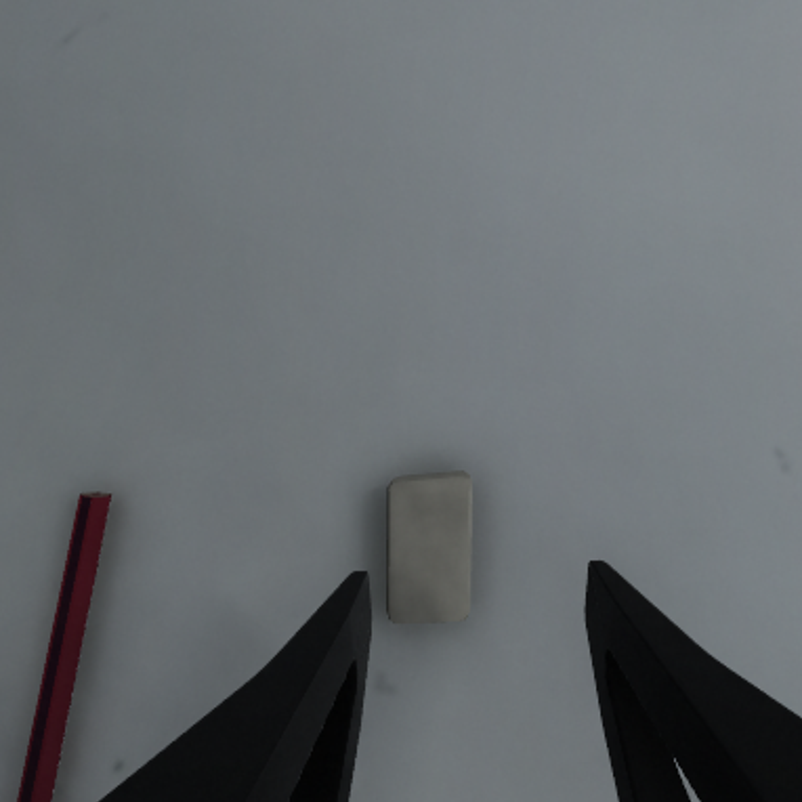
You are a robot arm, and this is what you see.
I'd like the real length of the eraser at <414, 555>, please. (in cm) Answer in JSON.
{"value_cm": 3.8}
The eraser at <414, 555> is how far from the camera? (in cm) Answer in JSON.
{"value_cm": 14.4}
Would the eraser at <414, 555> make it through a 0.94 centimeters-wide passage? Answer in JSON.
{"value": false}
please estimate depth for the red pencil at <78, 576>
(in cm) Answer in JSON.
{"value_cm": 14.8}
